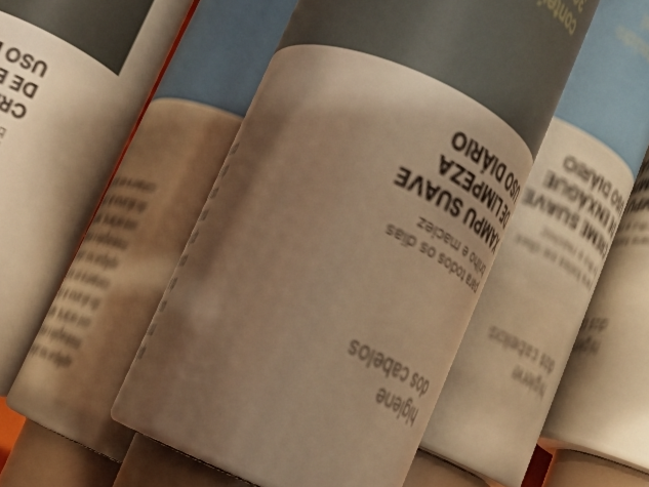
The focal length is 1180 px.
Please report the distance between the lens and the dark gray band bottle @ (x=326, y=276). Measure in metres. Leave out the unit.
0.210
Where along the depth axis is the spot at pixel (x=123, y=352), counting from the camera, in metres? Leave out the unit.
0.254
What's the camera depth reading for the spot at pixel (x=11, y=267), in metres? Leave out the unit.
0.266
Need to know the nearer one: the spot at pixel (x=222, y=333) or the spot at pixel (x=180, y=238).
spot at pixel (x=222, y=333)
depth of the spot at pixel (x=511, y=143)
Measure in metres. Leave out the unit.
0.226
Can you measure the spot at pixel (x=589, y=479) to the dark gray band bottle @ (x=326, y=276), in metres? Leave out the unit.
0.096
